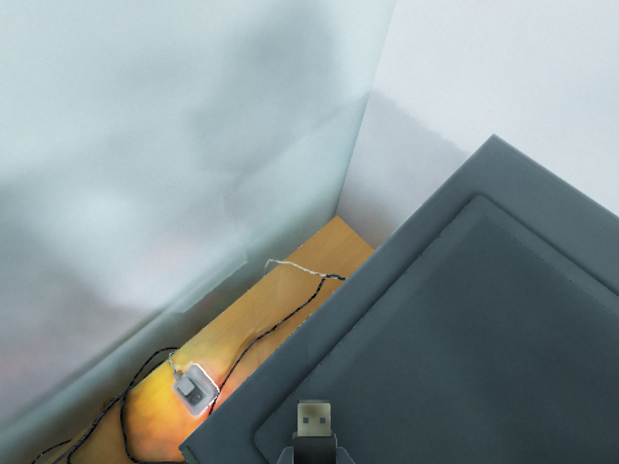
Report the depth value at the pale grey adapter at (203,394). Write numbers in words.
Forty-three centimetres
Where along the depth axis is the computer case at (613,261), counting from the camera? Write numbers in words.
Eighteen centimetres
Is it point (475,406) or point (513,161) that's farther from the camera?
Point (513,161)
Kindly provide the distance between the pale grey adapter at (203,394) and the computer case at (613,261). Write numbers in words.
Forty-nine centimetres
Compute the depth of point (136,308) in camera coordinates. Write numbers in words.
Forty-three centimetres
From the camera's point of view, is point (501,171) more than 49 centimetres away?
No
